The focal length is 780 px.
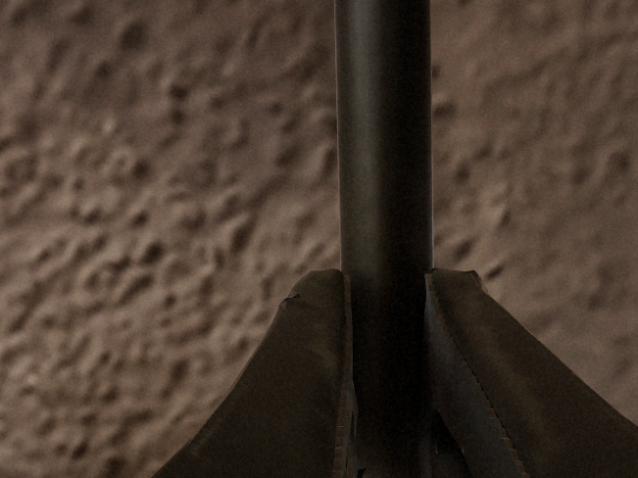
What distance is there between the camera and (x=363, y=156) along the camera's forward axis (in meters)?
0.077

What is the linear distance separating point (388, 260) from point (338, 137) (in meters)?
0.014

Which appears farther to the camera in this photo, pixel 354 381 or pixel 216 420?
pixel 354 381

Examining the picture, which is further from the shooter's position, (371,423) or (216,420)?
(371,423)

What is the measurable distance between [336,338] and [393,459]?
0.085ft

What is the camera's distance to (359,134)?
7.7 centimetres

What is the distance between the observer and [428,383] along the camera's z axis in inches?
2.92

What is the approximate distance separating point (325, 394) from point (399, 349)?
0.029m

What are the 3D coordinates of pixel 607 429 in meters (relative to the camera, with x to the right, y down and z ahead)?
(0.017, 0.011, 0.046)

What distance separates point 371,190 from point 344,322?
1.7 centimetres

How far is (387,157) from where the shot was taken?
77 mm

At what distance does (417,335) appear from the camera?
0.080m

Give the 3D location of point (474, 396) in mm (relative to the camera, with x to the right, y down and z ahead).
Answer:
(11, 11, 54)

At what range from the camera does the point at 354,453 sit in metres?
0.071

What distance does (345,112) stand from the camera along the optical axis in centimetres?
7.8

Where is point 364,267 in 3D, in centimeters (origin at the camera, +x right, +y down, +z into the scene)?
(0.5, 0.3, 7.9)

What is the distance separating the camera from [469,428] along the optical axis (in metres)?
0.056

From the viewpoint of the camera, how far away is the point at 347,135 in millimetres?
78

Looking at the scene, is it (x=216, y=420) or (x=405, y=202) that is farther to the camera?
(x=405, y=202)
